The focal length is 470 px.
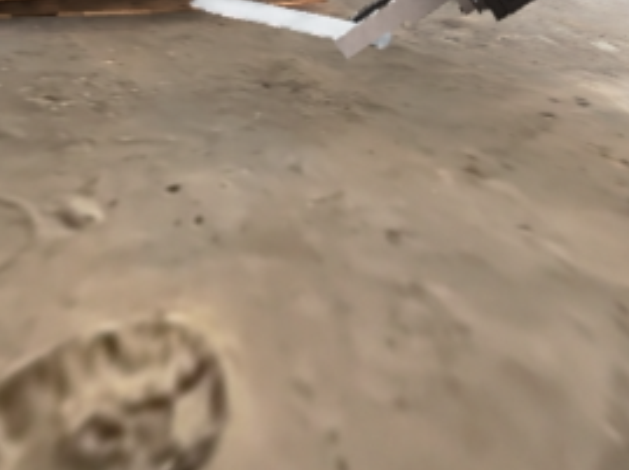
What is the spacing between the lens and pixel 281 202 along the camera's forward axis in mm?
234

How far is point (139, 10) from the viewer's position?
0.39 metres

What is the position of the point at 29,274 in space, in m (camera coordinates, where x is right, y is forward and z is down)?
(-0.089, 0.205, 0.007)

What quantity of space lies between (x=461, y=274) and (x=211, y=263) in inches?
3.84

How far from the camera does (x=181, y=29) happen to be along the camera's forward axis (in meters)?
0.39

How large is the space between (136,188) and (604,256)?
0.21m

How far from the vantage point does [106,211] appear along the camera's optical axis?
230mm

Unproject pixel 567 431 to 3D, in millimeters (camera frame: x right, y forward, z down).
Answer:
(80, 149, 59)

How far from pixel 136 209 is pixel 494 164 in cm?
17.4

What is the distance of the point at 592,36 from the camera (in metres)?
0.46

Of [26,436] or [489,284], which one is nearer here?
[26,436]

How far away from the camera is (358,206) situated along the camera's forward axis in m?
0.23

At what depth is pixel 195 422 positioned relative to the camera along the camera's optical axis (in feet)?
0.55

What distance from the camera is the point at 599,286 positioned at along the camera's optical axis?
0.609 ft

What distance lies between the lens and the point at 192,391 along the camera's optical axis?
0.18 meters

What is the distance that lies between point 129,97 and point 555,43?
39.1cm

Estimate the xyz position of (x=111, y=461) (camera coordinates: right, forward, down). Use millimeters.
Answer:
(-46, 164, 53)

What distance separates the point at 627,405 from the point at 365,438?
85 mm

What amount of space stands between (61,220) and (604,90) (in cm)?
35.8
